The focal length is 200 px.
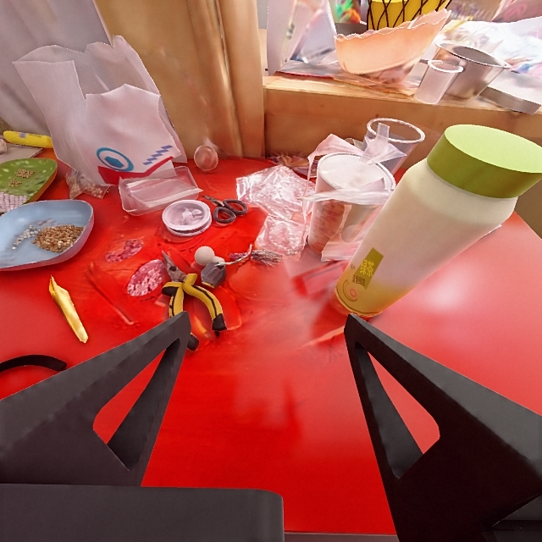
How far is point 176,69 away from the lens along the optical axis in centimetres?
34.3

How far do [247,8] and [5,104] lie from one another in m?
0.54

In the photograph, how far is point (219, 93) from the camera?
355 millimetres

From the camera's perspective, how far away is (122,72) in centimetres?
31.7

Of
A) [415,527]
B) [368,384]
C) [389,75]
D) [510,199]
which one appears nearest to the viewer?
[415,527]

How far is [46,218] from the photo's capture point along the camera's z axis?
334 millimetres

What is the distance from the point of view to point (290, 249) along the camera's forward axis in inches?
12.69

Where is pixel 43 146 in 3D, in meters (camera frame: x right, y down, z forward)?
(-0.519, -0.283, 0.453)

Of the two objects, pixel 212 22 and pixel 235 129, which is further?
pixel 235 129

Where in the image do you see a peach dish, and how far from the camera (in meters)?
(392, 51), 0.335 meters

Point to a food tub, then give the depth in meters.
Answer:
(334, 215), 0.244 meters

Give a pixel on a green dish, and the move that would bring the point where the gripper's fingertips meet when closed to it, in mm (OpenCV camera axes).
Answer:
[41,167], offset (-471, -243, 296)

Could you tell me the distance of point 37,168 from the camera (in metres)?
0.41

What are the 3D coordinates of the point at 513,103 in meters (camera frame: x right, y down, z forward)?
(0.445, -0.307, 0.364)

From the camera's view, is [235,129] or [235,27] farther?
[235,129]

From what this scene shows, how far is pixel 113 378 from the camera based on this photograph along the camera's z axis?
0.06 metres

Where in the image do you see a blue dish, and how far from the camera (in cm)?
(58, 215), 33.7 cm

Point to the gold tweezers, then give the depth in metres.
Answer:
(63,301), 0.255 metres

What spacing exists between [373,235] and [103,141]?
39.9cm

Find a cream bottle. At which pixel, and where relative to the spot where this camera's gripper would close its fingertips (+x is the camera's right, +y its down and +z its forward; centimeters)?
(470, 195), offset (12.5, -7.6, 0.9)

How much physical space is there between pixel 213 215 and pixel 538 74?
0.76 metres

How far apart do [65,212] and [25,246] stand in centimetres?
7.7

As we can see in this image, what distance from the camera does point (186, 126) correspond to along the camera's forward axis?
41.5 cm
